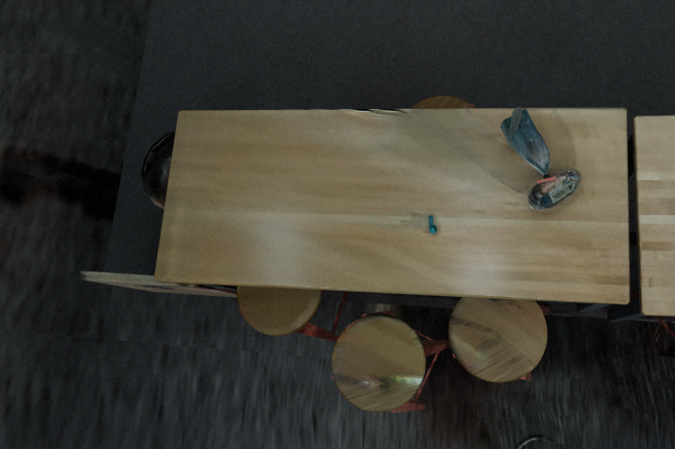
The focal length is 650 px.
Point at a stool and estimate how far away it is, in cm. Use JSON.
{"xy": [511, 338], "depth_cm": 219.6}
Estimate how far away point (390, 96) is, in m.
3.19
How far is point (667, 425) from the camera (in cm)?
261.0
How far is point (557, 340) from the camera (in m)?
2.77
